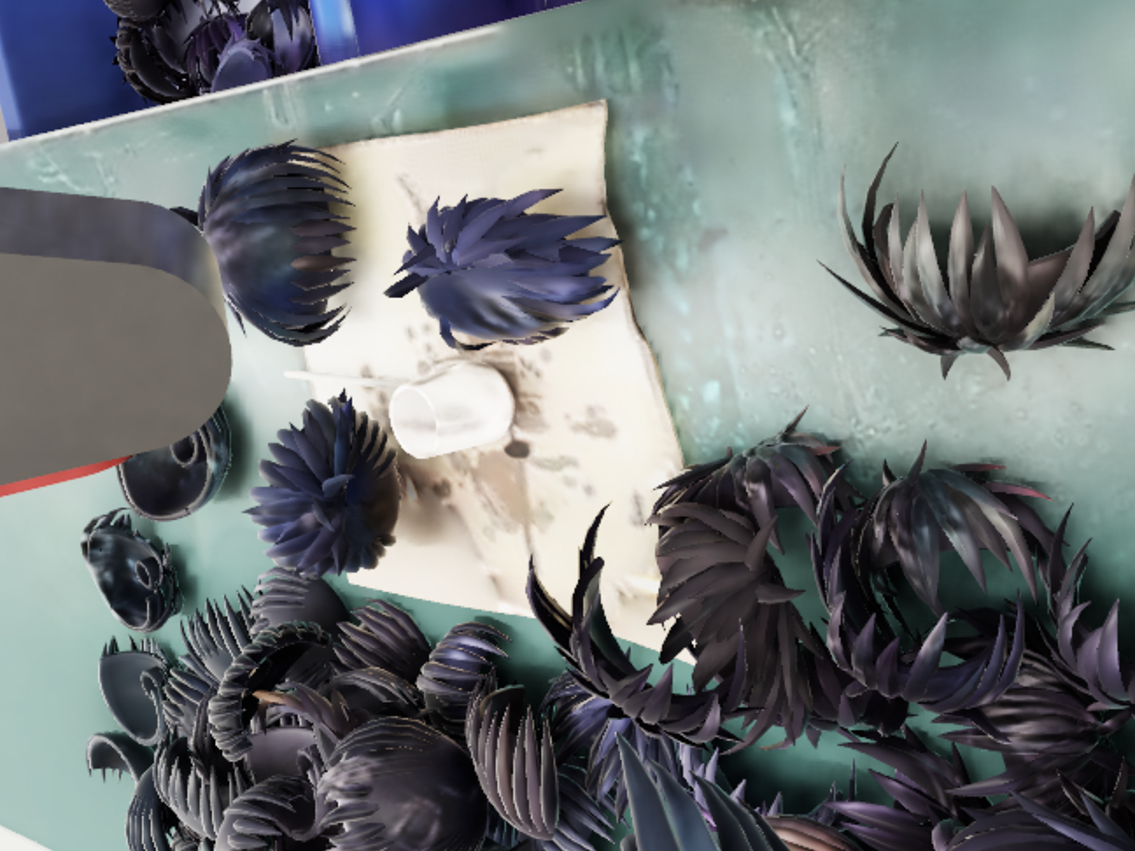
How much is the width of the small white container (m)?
approx. 0.025 meters

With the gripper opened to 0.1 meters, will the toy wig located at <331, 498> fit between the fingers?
yes

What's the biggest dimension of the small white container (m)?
approx. 0.037 meters

